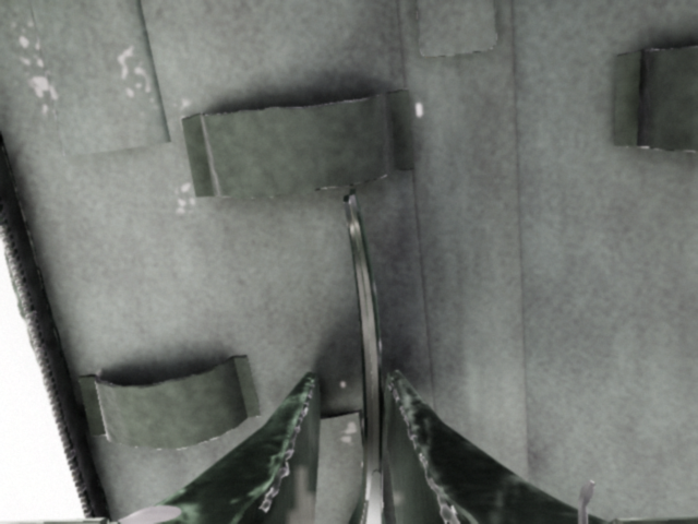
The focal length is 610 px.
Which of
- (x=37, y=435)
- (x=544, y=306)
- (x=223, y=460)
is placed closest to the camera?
(x=223, y=460)

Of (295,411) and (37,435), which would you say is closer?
(295,411)

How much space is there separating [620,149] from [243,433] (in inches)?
4.24

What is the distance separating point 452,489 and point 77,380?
10.5cm

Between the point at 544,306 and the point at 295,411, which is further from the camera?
the point at 544,306

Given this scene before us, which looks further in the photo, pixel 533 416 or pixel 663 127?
pixel 533 416

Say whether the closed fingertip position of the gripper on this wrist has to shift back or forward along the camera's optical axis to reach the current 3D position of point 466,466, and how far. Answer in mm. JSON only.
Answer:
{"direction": "back", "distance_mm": 53}

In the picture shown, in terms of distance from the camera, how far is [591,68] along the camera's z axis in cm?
11.4

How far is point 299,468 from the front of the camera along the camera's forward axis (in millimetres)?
109

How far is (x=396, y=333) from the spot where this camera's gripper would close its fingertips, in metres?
0.014

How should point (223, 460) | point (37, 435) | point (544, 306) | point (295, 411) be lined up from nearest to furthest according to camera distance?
point (223, 460)
point (295, 411)
point (544, 306)
point (37, 435)

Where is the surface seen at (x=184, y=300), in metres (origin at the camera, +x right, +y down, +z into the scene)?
(-0.038, 0.009, 0.141)

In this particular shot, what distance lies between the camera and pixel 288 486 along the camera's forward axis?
96 mm

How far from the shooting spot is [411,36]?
12.2 centimetres

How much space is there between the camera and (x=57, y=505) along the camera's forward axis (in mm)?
164

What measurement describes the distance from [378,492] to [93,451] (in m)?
0.073

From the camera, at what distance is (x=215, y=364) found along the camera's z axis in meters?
0.146

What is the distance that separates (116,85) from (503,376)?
0.106 meters

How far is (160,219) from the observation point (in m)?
0.135

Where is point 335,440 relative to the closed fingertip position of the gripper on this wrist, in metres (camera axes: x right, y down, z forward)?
(-0.004, 0.020, 0.011)

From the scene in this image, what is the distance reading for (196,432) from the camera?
0.467 ft

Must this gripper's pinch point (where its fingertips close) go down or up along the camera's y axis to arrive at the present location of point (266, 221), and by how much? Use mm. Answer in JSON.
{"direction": "up", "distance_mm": 33}

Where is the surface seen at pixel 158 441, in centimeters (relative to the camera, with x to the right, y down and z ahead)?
(-4.4, 4.2, 14.2)

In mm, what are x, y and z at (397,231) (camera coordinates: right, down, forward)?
(11, -7, 136)

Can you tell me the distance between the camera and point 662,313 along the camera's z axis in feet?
0.405

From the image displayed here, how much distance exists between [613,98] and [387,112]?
4.3 cm

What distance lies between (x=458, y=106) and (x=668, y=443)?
0.086 meters
